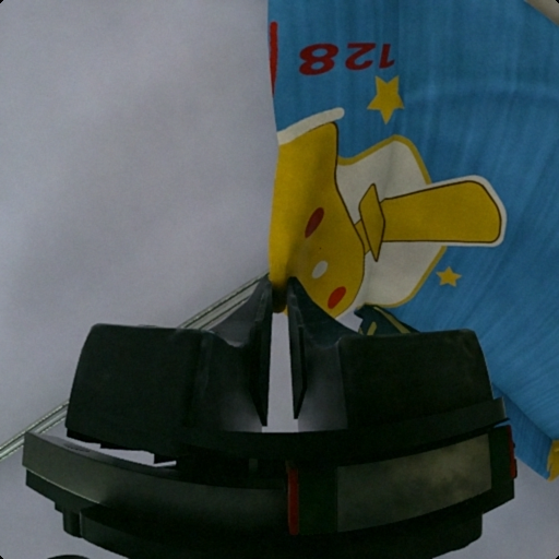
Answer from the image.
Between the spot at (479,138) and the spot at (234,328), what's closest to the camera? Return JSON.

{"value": "spot at (234,328)"}

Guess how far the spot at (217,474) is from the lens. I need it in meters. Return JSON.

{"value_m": 0.084}

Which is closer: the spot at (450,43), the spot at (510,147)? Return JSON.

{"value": "spot at (450,43)"}

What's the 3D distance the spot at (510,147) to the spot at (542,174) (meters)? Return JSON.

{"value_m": 0.027}

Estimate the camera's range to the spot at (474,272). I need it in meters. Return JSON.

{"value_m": 0.171}

